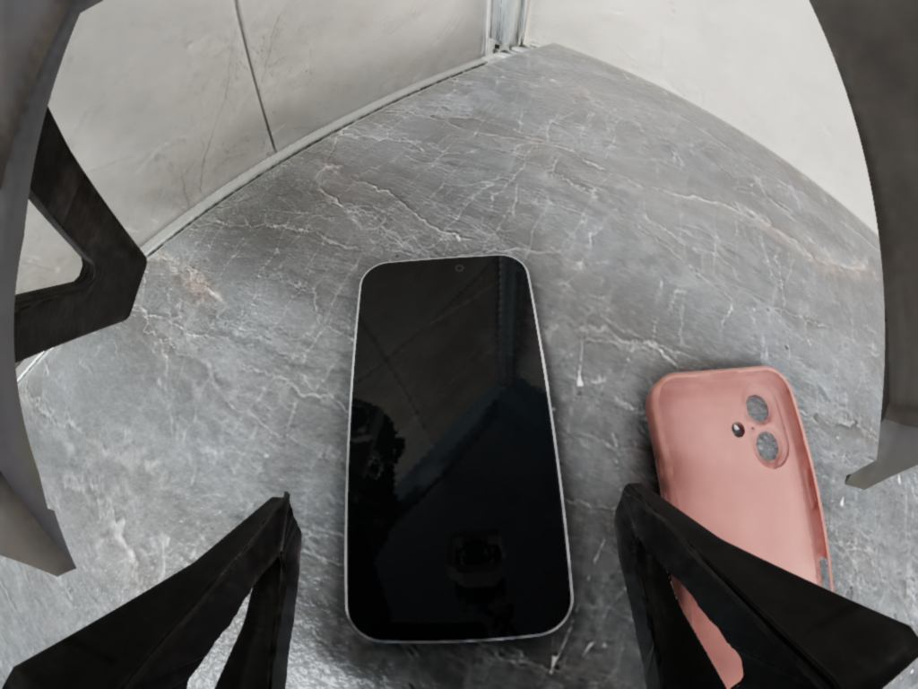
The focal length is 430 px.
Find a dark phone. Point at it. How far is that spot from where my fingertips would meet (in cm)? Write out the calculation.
Where the fingertips would meet: at (457, 519), depth ≈ 9.8 cm
Dark phone: at (481, 495), depth ≈ 13.0 cm
Forward = object depth - fingertip depth = 13.0 - 9.8 = 3.2 cm
Right of the fingertips ≈ 0.8 cm
Down from the fingertips ≈ 0.5 cm
Distance = √(forward² + right² + down²) = √(3.2² + 0.8² + 0.5²) = 3.3 cm
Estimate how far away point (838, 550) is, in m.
0.12
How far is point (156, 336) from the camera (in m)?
0.17
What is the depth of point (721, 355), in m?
0.17
